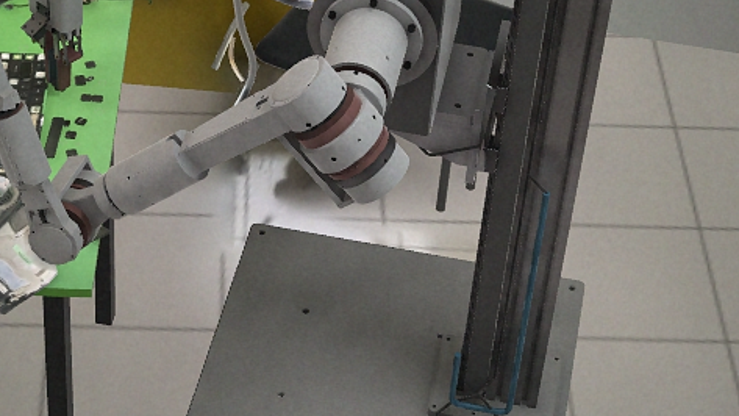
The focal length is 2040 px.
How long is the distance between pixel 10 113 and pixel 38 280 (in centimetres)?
36.1

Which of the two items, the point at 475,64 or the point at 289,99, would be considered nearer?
the point at 289,99

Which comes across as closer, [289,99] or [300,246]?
[289,99]

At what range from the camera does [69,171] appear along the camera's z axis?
8.444 ft

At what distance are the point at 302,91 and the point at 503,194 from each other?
56.7 centimetres

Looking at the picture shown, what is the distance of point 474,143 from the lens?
109.33 inches

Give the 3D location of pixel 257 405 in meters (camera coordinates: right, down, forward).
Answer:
(-0.171, 0.301, 3.112)

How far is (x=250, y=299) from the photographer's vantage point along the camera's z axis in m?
3.284

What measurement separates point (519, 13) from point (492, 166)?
0.253m

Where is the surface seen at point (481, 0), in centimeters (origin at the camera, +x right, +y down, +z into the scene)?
(21.5, -39.5, 390.1)

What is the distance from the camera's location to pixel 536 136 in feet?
9.150

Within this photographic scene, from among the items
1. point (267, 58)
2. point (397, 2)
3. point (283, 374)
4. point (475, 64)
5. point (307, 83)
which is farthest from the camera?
point (267, 58)

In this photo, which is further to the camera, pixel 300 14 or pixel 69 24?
pixel 300 14

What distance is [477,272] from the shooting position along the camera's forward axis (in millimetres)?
2935

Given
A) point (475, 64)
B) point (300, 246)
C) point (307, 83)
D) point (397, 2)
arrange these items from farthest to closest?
1. point (300, 246)
2. point (475, 64)
3. point (397, 2)
4. point (307, 83)

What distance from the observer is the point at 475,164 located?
110.29 inches

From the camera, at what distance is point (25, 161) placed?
2.452 m

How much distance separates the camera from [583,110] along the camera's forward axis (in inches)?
108.09

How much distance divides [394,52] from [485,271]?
53.4 centimetres

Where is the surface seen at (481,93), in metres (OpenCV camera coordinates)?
(0.152, -0.156, 2.770)

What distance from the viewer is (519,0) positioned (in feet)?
8.582

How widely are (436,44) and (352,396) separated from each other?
776mm

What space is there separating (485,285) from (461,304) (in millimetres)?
372
